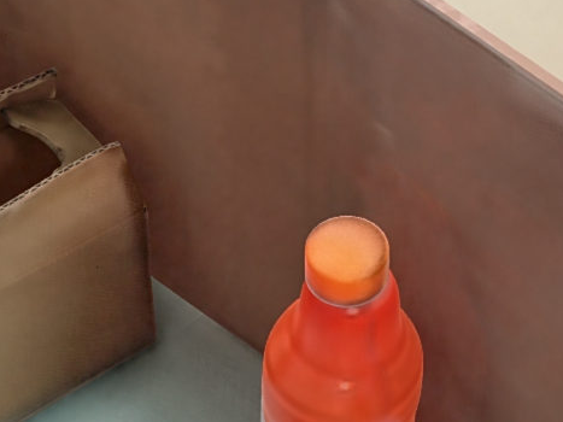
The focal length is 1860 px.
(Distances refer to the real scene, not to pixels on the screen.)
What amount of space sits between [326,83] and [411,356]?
6.04 inches

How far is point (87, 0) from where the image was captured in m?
1.11

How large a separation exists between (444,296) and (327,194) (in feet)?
0.30

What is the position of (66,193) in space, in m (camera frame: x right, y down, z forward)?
(-0.127, -0.010, 1.111)

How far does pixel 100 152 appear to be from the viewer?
3.645 ft

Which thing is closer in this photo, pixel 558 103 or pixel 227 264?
pixel 558 103

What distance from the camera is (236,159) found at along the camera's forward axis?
3.624ft

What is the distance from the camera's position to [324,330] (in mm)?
967

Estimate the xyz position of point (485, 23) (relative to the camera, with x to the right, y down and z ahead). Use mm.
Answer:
(158, -145, 1441)

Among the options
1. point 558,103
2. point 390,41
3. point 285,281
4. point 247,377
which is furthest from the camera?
point 247,377

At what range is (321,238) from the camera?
37.21 inches

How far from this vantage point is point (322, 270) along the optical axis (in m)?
0.93

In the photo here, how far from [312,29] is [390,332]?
16.3 centimetres

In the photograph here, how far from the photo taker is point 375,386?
38.82 inches

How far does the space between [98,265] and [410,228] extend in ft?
0.81

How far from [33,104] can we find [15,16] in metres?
0.06

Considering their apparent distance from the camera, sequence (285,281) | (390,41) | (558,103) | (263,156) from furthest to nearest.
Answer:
(285,281), (263,156), (390,41), (558,103)

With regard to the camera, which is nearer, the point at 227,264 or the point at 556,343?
the point at 556,343

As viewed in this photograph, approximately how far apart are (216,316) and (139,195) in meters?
0.15

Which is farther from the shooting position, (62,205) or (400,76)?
(62,205)

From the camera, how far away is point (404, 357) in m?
0.99

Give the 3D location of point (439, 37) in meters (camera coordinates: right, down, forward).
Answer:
(0.074, -0.081, 0.877)

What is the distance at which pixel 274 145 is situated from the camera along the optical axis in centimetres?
106.3
